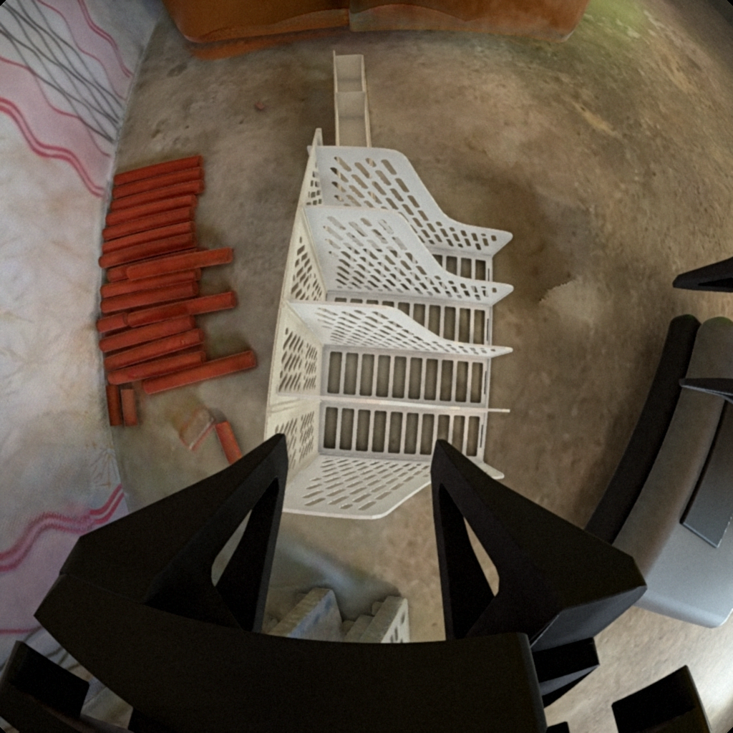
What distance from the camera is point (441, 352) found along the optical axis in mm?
520

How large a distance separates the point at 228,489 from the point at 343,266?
0.382 metres

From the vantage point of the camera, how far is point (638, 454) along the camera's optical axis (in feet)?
1.384

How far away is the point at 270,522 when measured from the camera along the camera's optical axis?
9.4 centimetres

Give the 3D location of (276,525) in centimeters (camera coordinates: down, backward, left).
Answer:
(4.9, -9.9, 2.8)

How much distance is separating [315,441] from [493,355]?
0.288 m

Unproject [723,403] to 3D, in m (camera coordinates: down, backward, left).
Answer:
(0.053, -0.323, -0.514)

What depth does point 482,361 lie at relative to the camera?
0.525 metres

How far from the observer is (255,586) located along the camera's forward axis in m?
0.081

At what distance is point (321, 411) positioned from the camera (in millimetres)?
518

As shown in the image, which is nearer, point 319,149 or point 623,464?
point 319,149

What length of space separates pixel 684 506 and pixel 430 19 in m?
0.992

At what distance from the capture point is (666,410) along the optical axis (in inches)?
16.17

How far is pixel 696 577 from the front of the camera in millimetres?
307

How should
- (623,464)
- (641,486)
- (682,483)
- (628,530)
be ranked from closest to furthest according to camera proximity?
1. (682,483)
2. (628,530)
3. (641,486)
4. (623,464)

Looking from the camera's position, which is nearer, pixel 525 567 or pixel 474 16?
pixel 525 567

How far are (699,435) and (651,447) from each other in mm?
88
